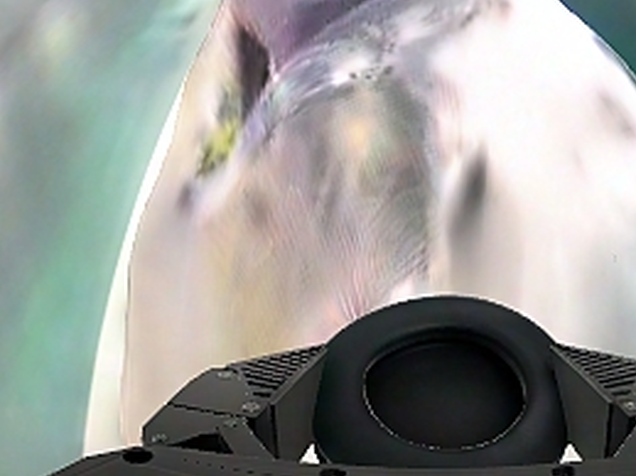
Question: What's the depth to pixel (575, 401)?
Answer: Close to 4.5 inches.

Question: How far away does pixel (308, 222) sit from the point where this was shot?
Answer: Roughly 20.6 inches.

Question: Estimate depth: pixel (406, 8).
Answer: Pixel (406, 8) sits about 16.5 inches away.

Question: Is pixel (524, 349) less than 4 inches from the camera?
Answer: No

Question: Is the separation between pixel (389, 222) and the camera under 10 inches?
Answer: No

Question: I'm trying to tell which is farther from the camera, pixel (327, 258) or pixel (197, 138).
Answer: I'd go with pixel (327, 258).

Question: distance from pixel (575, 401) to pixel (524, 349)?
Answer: About 1.4 inches, straight-line.

